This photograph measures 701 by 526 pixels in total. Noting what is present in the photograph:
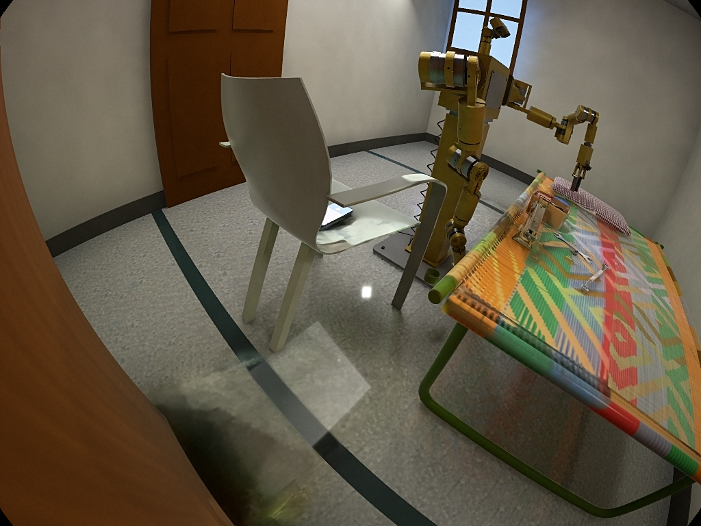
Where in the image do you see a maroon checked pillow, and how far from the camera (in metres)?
(559,184), 1.453 metres

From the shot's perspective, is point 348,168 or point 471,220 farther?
point 348,168

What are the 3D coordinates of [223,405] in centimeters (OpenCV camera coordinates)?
(-39.5, 44.4, 78.5)

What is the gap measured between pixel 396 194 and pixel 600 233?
141.0cm

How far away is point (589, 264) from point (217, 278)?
61.07 inches

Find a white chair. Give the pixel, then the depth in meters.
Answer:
(272,154), 0.583 meters

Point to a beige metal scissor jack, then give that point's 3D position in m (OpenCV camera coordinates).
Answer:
(535,221), at (0.589, -0.132, 0.805)

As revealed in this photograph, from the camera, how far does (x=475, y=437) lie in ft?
2.48

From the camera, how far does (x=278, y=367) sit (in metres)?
0.93

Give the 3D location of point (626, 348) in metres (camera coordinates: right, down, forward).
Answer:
(0.788, 0.246, 0.555)

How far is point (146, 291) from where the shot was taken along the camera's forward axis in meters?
1.08

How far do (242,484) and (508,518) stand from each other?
78.6 cm

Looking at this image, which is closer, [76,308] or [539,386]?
[76,308]

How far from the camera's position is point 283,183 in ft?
2.07

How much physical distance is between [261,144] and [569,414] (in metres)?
1.39

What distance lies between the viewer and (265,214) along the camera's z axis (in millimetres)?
830

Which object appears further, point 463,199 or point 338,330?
point 338,330

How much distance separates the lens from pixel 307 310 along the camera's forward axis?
1149mm

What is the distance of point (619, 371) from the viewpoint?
494 mm

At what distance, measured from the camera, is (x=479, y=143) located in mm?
801
